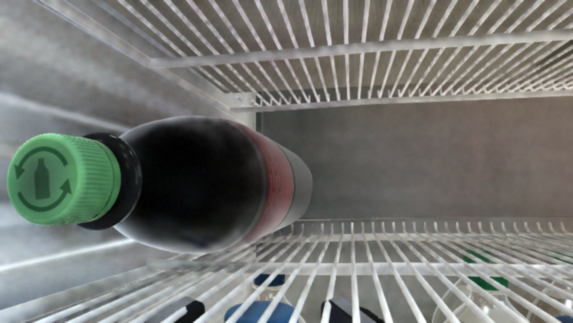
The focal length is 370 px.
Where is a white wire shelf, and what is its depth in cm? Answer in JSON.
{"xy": [560, 271], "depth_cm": 18.6}
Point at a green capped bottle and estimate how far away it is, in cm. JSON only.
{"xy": [224, 186], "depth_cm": 17.5}
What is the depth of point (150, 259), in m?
0.234
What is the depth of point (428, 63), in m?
0.290
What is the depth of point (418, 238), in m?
0.358
